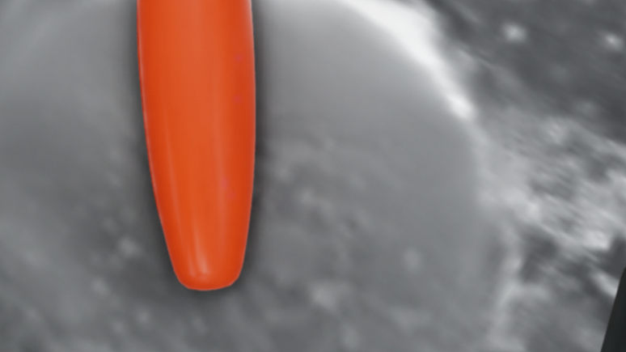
| the spot at (15, 121) depth | 16cm |
| dist the spot at (429, 50) to the spot at (258, 51) | 3cm |
| distance from camera to the spot at (429, 50) | 16cm |
| est. distance the spot at (398, 343) to the spot at (15, 121) | 8cm |
| sensor-to-spot at (398, 343) distance | 16cm |
